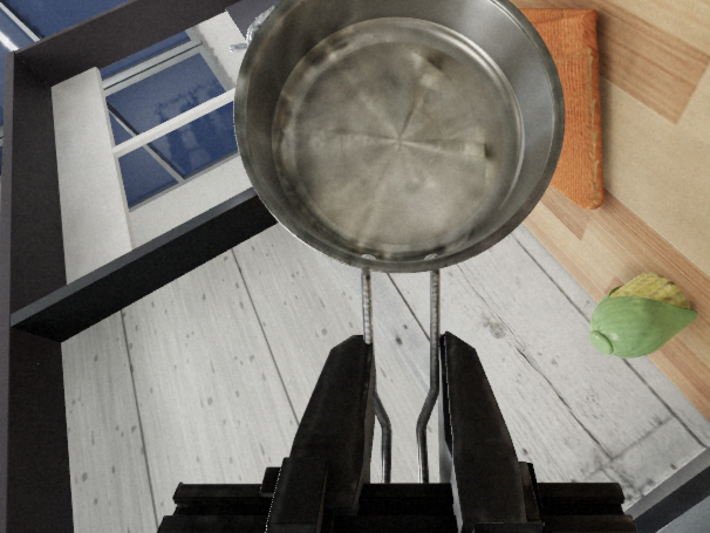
The depth of the silver metal pot at (369, 84) is 14.3cm.
Looking at pixel (572, 97) and pixel (40, 336), the camera sits closer to pixel (572, 97).
Pixel (606, 341) lies at roughly 18.9cm from the camera.
Pixel (517, 154) lies at roughly 13.4cm from the camera.
